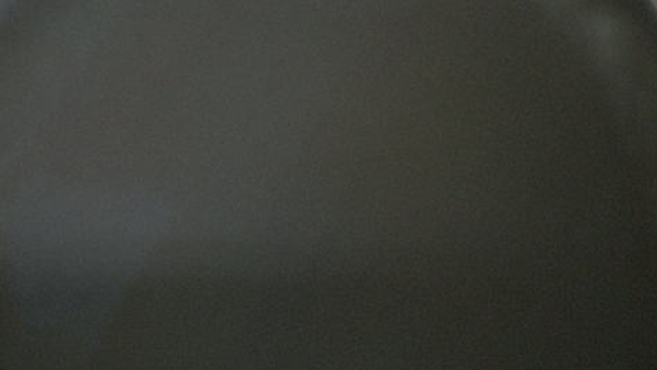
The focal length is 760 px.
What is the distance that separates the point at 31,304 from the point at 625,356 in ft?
0.135

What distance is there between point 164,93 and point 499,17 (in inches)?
0.95

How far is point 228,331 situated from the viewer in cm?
5.3

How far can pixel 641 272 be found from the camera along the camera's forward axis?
2.11 inches

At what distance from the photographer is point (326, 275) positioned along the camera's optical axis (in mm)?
53

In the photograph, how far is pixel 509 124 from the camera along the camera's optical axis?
0.053 m

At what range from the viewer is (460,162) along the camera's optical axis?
0.053 m

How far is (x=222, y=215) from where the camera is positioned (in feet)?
0.174

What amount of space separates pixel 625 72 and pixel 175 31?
3.2 cm

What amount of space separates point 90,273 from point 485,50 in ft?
0.104

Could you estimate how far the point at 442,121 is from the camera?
53 mm

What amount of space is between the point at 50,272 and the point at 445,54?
3.1 centimetres

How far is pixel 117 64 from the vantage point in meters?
0.053

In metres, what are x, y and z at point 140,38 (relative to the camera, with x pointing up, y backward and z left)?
(0.010, -0.053, 0.013)

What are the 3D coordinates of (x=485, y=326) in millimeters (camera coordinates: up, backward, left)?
(-10, -53, -11)

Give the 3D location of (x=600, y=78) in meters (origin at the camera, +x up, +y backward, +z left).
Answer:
(0.007, -0.054, -0.019)

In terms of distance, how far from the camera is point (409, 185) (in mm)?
53
